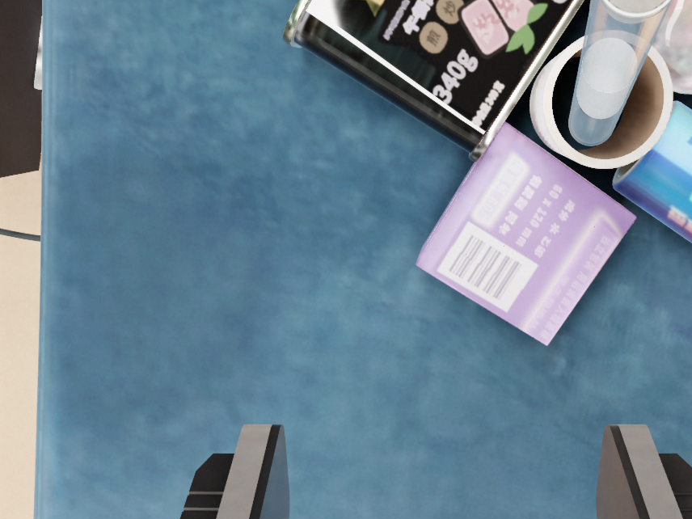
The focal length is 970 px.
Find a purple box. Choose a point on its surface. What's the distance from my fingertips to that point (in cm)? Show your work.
Where the fingertips would meet: at (444, 472), depth: about 17.4 cm
Purple box: at (553, 218), depth: about 40.1 cm
Forward = object depth - fingertip depth = 40.1 - 17.4 = 22.7 cm
Right of the fingertips: about 5.2 cm
Down from the fingertips: about -7.3 cm
Total distance = sqrt(forward^2 + right^2 + down^2) = sqrt(22.7^2 + 5.2^2 + (-7.3)^2) = 24.4 cm
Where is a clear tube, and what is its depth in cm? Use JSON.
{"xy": [609, 77], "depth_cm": 30.1}
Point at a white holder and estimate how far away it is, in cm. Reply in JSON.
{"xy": [633, 128], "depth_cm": 38.5}
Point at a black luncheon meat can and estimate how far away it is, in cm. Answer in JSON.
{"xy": [470, 7], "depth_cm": 37.8}
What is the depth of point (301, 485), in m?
0.486
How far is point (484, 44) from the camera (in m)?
0.382
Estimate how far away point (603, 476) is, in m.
0.173
